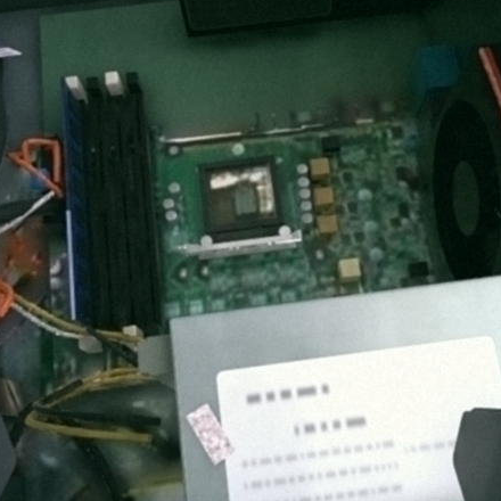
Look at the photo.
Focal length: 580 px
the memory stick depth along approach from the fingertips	23.8 centimetres.
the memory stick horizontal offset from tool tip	Left by 10.4 centimetres.
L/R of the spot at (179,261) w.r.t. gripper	Left.
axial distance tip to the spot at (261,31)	32.8 centimetres.
